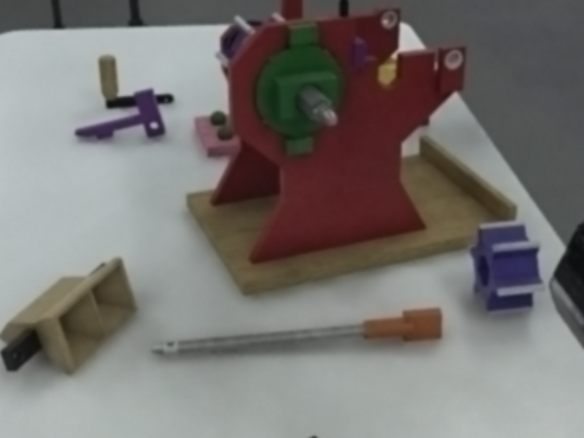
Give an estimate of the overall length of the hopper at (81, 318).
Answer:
11.1cm or so.
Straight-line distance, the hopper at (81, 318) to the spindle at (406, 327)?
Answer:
Roughly 23.7cm in a straight line.
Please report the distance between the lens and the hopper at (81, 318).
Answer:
About 71.4cm from the camera.
